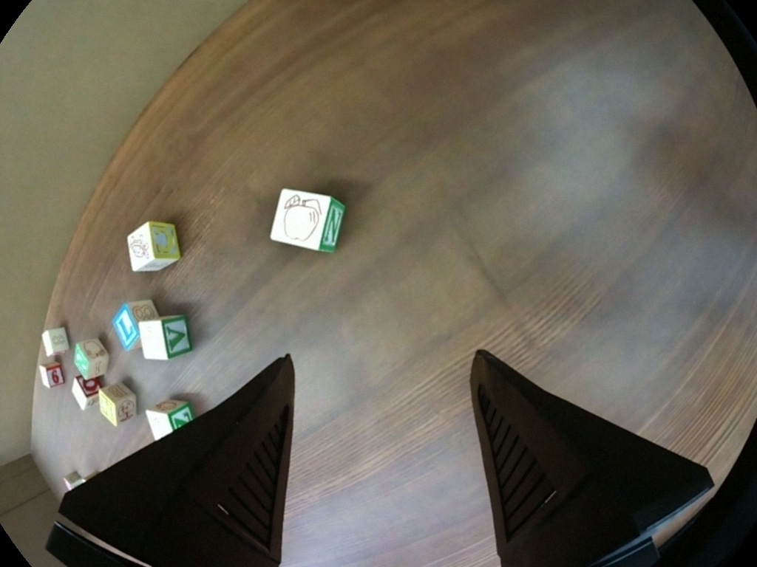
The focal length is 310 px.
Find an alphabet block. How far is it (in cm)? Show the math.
Pixel: (301, 211)
Edges: (302, 246), (314, 193)
Span in pixels = √((314 - 302)² + (246 - 193)²) = 54 px
Real span ≈ 2.9 cm
Depth = focal length · real span / span in pixels = 310 · 2.9 / 54 = 16.6 cm
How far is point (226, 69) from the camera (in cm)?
19.6
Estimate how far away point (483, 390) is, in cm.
8.5
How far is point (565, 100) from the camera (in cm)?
16.0
